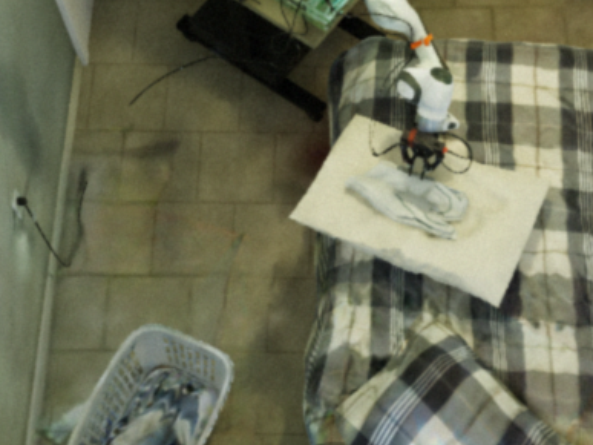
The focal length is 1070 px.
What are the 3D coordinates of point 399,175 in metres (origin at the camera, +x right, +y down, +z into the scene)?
(0.315, -0.143, 3.283)

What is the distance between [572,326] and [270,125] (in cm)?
163.2

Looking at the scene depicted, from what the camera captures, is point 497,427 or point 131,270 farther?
point 131,270

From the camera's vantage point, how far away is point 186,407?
12.117 ft

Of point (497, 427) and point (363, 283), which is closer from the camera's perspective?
point (497, 427)

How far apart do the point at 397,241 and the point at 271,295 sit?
0.940m

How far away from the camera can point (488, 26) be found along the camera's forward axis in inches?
177.53

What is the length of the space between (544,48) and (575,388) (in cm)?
122.0

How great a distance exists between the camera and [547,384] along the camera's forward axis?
10.183 feet

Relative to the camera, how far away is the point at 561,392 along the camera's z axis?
308.9 centimetres

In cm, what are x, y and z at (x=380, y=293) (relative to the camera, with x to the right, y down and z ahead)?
(25.8, 21.8, 326.1)

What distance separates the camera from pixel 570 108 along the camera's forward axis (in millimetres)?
3516

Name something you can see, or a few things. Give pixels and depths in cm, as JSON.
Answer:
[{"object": "laundry basket", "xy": [149, 361], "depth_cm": 385.7}, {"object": "towel", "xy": [432, 209], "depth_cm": 327.4}]

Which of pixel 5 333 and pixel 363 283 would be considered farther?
pixel 5 333

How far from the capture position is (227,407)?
12.559 ft

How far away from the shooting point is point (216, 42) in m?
4.312

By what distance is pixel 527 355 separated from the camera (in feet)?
10.362

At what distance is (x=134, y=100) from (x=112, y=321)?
0.954m
